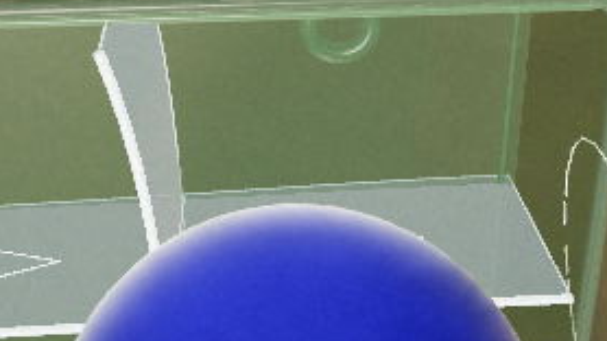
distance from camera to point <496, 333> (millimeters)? 108 mm
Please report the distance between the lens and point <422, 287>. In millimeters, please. 105 mm
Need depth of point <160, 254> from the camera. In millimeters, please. 112 mm
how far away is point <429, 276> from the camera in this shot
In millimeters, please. 107 mm
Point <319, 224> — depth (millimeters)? 110 mm
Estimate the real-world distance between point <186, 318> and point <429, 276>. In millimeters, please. 23 mm
